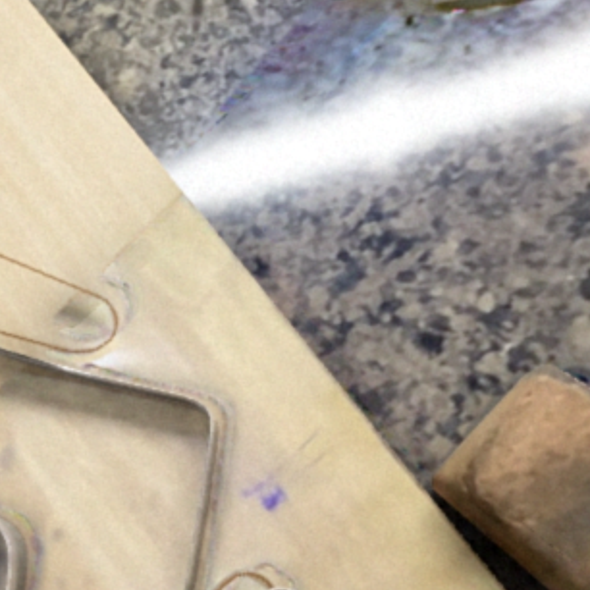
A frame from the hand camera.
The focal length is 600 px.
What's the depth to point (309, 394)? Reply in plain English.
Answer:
From where the picture was taken, point (309, 394) is about 0.161 meters away.
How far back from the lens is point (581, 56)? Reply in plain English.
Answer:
Point (581, 56) sits 0.229 meters from the camera.
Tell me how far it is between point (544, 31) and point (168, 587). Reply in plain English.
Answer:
The 3D distance between point (544, 31) and point (168, 587) comes to 0.224 meters.
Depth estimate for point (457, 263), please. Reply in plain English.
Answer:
Point (457, 263) has a depth from the camera of 0.196 meters.
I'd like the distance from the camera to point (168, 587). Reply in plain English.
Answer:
The estimated depth of point (168, 587) from the camera is 0.140 meters.
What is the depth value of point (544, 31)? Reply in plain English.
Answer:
The range from the camera to point (544, 31) is 0.234 meters.
